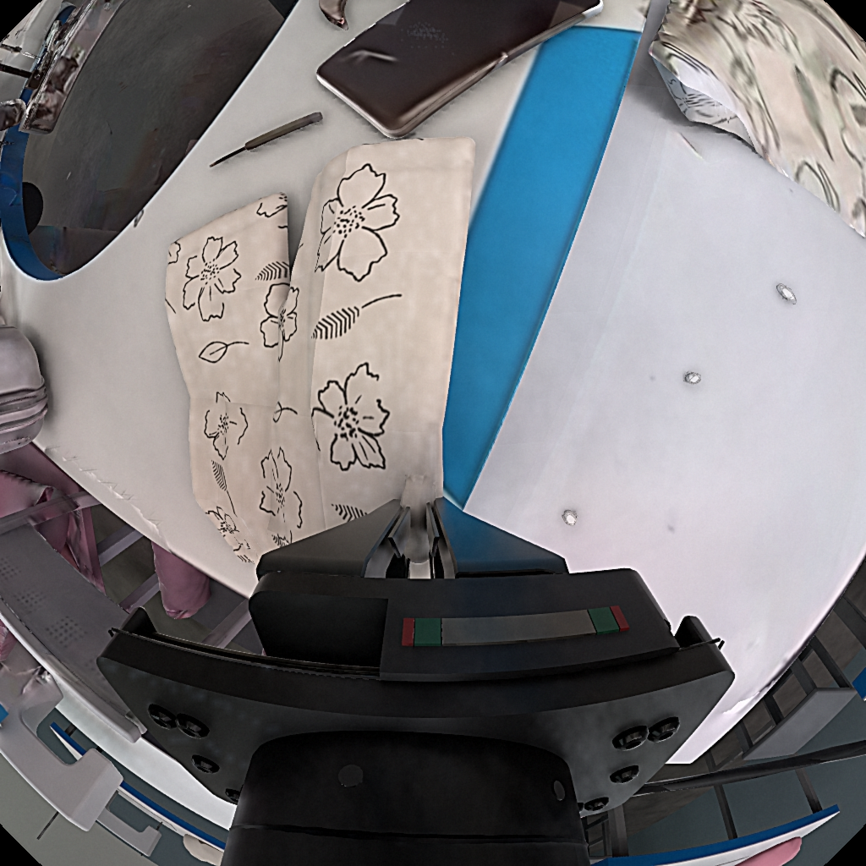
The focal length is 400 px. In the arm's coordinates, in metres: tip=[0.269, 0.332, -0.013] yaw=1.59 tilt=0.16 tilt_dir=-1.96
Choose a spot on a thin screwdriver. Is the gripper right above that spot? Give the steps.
Thin screwdriver: pixel (249, 146)
Spot straight below the gripper: (445, 450)
Error right in the picture ≈ -0.115 m
Error up in the picture ≈ 0.180 m
Picture right, in the arm's axes = (cos(yaw), sin(yaw)) = (cos(1.59), sin(1.59)) = (-0.019, 1.000)
Picture up, in the arm's axes = (-sin(yaw), cos(yaw)) = (-1.000, -0.019)
Move = error right × picture right + error up × picture up = -0.115 × (-0.019, 1.000) + 0.180 × (-1.000, -0.019) = (-0.178, -0.118) m
New position = tip + move = (0.269, 0.332) + (-0.178, -0.118) = (0.091, 0.214) m
Distance to move = √((-0.178)² + (-0.118)²) = 0.214 m
Lined up (within 0.02 m)? 0.214 ≥ 0.02, so no
